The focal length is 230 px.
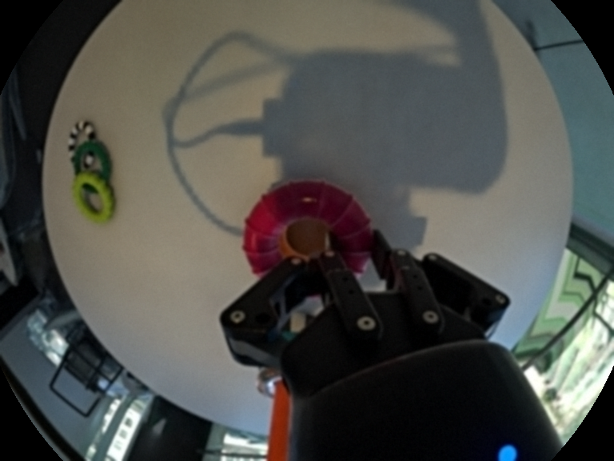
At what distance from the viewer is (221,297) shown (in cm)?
23.8

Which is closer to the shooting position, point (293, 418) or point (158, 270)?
point (293, 418)

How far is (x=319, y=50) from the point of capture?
0.479 ft

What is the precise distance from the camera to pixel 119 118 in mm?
163

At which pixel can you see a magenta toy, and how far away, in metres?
[356,252], 0.154 metres

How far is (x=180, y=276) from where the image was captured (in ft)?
0.76

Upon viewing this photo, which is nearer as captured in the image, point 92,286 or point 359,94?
point 359,94

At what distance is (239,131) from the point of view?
0.17 m

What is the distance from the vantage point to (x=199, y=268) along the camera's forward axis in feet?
0.74

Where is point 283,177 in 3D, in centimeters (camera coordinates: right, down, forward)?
(-2.0, -4.4, 18.8)

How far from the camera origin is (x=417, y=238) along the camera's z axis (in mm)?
206

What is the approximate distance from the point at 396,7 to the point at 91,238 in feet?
1.42

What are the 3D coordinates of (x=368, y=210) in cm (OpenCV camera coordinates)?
(5.4, -1.7, 19.7)

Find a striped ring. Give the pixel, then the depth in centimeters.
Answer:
[71,145], 16.2 centimeters

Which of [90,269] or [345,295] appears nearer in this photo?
[345,295]

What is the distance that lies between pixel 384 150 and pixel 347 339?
15.5cm

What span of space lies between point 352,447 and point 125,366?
0.58 metres

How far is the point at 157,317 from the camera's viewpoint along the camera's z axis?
10.24 inches

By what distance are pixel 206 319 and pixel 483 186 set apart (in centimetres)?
34.7
